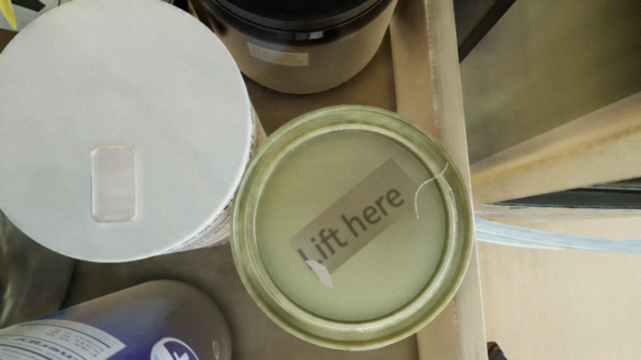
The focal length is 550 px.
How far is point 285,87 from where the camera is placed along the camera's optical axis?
0.290m

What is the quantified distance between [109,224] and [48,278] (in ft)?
0.426

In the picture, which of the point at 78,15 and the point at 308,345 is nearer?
the point at 78,15

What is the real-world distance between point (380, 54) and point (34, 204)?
0.205 metres

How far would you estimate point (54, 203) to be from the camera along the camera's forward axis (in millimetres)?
164

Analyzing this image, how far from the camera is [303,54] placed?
9.19 inches

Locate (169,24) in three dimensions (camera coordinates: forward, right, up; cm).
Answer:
(17.0, -4.7, 4.8)

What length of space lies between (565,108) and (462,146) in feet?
0.131

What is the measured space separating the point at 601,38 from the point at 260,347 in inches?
8.59

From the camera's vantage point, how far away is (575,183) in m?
0.293

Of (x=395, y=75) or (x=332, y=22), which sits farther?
(x=395, y=75)

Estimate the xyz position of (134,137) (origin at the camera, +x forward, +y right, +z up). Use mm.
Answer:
(166, -56, 13)

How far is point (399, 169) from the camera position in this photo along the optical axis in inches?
7.04

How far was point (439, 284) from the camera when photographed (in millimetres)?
174

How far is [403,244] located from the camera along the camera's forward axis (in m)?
0.177

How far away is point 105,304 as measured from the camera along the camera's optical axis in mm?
199

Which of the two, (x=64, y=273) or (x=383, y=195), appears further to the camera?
(x=64, y=273)
